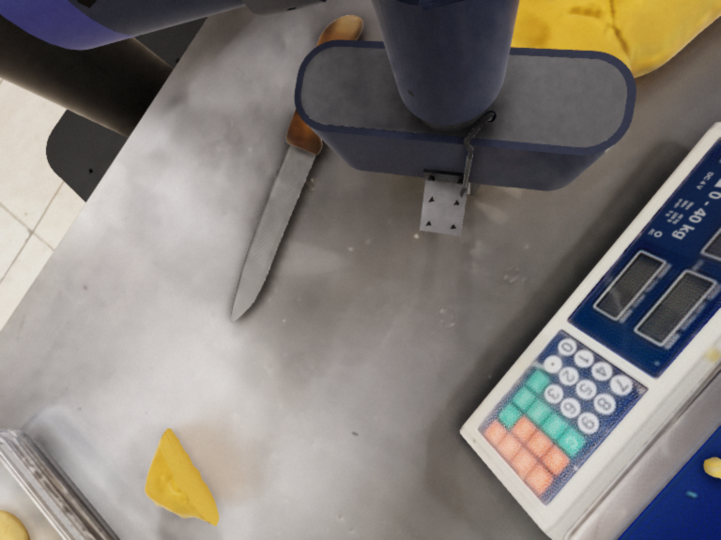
| estimated 3D distance, the knife at pixel 285,187 to the baking tray at pixel 25,447 (meters) | 0.369 |
| the baking tray at pixel 25,447 distance from lens (meters) | 0.447 |
| farther from camera (point 188,28 vs the knife at pixel 285,187) | point 188,28 |
| depth difference (point 298,56 farther than point 477,119) (meters) | 0.231 |
| depth of point 515,299 (meters) | 0.391 |
| point 125,309 to point 188,28 straight line (meters) | 0.790 |
| measured depth of point 610,478 (meters) | 0.293 |
| farther from lens, point 142,46 or point 125,309 | point 142,46 |
